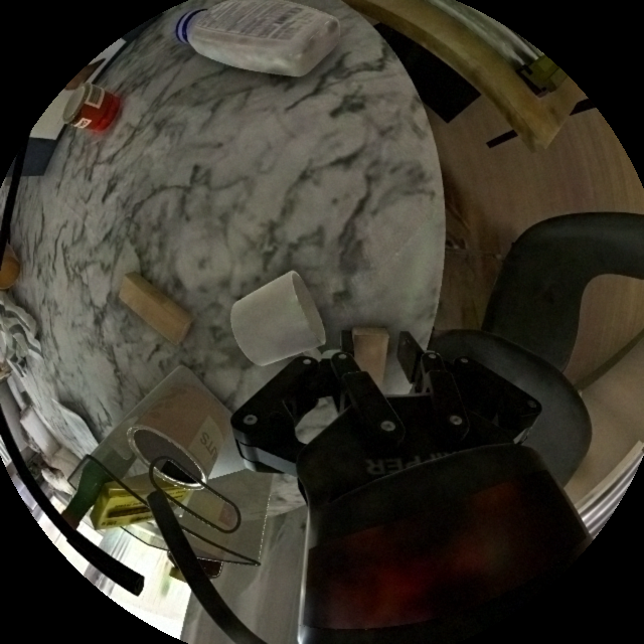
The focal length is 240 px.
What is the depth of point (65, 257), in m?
0.161
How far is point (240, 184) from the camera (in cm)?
14.4
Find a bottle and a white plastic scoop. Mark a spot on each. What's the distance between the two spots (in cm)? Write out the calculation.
Bottle: at (279, 57), depth ~ 8.3 cm
White plastic scoop: at (277, 332), depth ~ 13.0 cm
Difference across the image ~ 17.4 cm
Depth difference = 13.0 - 8.3 = 4.7 cm
Straight-line distance = sqrt(difference across the image**2 + depth difference**2) = sqrt(17.4**2 + 4.7**2) = 18.0 cm
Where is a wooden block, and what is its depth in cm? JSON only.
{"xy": [145, 298], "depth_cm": 15.9}
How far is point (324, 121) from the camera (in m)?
0.126
